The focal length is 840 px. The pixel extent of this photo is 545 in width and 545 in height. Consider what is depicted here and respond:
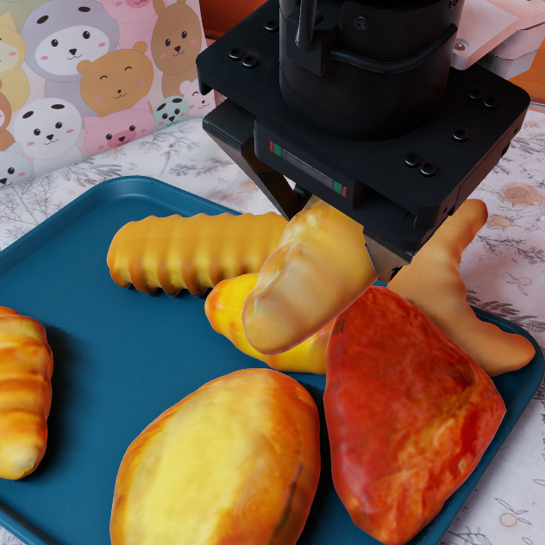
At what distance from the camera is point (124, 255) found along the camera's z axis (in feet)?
1.87

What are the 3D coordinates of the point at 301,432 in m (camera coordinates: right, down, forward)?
(0.015, 0.083, 0.441)

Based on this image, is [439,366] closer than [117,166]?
Yes

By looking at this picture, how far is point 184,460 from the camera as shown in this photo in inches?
16.75

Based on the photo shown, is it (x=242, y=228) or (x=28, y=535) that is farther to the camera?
(x=242, y=228)

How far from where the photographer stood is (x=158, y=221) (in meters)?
0.58

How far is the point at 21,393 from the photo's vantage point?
0.48 meters

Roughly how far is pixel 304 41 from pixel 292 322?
0.441 ft

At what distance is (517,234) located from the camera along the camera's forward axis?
0.60 metres

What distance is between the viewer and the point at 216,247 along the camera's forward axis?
0.56m

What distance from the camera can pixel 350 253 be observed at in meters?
0.34

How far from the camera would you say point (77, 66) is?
2.206 ft

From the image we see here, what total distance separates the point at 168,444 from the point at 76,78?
358 mm

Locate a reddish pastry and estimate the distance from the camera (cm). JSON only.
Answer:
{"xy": [392, 483], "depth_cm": 42.2}

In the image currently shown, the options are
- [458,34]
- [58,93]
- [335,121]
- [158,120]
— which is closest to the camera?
[335,121]

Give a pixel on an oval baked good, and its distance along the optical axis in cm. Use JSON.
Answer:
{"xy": [177, 534], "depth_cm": 40.1}

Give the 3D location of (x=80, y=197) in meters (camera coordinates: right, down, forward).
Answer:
(-0.149, -0.058, 0.667)

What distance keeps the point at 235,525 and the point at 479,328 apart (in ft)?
0.61

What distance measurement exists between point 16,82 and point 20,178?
89 millimetres
